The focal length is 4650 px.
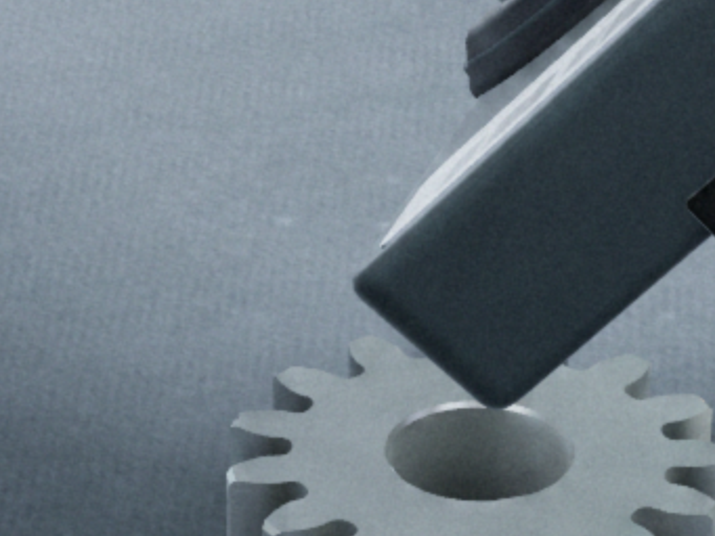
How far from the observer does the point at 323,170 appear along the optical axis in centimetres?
48.2

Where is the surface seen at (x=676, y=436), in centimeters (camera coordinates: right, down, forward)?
(2.7, 1.4, 39.1)

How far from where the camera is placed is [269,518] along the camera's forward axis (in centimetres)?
37.7

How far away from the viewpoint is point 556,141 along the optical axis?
0.947 feet

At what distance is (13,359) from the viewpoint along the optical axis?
448 mm

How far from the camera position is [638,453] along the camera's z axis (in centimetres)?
38.6

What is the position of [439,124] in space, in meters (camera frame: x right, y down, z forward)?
(0.009, -0.015, 0.491)

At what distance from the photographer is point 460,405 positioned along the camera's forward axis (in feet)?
1.290

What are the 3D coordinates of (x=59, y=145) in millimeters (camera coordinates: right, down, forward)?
(-31, -13, 486)

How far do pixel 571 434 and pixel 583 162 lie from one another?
0.102 m

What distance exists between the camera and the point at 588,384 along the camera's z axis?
0.396 metres

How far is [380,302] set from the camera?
0.981ft

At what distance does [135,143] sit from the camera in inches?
19.17
